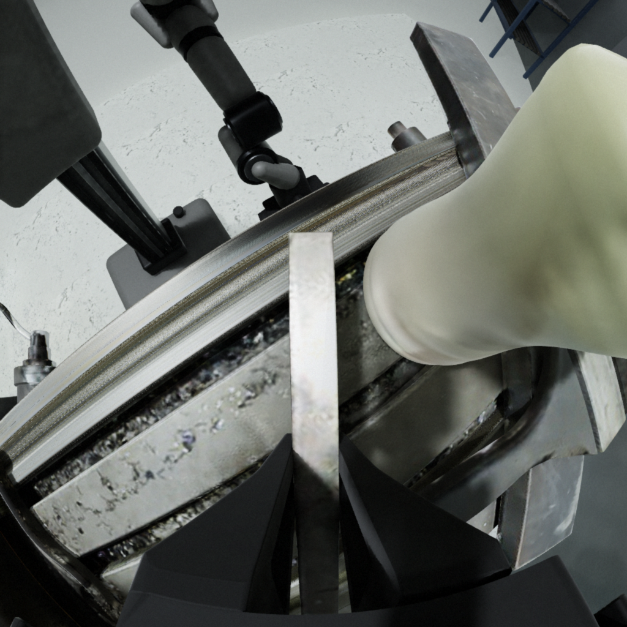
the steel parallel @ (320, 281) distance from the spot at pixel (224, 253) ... 0.079m
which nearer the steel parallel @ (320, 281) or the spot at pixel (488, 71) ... the steel parallel @ (320, 281)
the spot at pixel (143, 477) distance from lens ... 0.131m
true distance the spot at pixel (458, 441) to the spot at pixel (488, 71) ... 0.306m
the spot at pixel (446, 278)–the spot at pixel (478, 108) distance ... 0.175m
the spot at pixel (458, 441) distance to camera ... 0.177m
